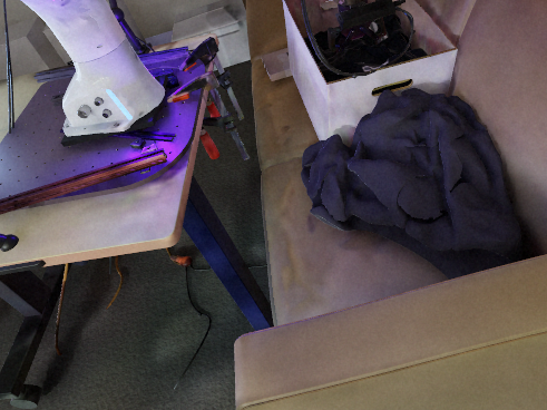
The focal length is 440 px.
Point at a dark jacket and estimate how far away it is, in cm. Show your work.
Location: (428, 169)
Endpoints: (311, 213), (502, 162)
Apparent size = √((502 - 311)² + (213 - 162)²) = 198 px
True size ≈ 39.4 cm
Distance = focal length · true size / apparent size = 440 · 39.4 / 198 = 87.6 cm
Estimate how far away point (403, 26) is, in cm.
123.4
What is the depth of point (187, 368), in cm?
131.1
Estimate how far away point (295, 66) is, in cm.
127.2
